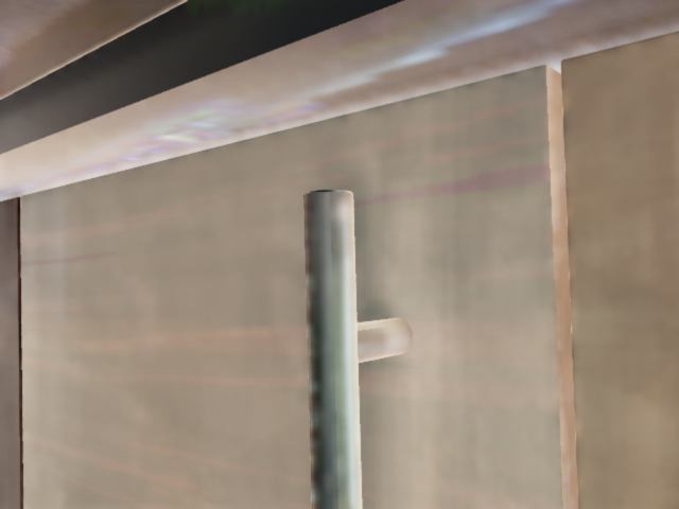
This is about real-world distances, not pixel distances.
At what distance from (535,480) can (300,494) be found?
0.258 feet

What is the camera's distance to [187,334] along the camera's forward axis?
8.94 inches

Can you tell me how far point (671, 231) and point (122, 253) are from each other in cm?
21.0

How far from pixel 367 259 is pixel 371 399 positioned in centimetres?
3.9

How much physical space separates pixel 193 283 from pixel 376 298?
85mm

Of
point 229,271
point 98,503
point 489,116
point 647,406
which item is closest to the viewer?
point 647,406

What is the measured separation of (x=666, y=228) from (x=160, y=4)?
0.12m

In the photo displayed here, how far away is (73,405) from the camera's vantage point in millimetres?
286

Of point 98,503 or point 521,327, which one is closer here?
point 521,327

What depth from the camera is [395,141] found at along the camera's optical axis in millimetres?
165

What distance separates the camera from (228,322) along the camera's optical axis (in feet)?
0.69

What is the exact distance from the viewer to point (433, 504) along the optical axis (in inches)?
6.16

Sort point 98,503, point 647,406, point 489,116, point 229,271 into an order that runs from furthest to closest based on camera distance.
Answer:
1. point 98,503
2. point 229,271
3. point 489,116
4. point 647,406

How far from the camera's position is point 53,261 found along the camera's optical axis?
30.1 cm

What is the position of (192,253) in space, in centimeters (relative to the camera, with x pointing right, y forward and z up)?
(-5.5, 22.5, 0.0)

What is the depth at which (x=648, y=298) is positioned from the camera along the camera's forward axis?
0.405 ft

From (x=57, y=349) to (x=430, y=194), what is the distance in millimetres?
223

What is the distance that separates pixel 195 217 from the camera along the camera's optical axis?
0.22 meters

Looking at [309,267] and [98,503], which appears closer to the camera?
[309,267]

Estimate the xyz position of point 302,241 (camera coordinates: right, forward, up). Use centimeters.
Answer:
(-1.1, 18.8, 0.4)

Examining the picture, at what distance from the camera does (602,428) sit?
0.13m

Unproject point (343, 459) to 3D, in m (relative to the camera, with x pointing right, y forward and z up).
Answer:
(0.001, 0.137, -0.047)

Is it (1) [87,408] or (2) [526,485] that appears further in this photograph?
(1) [87,408]
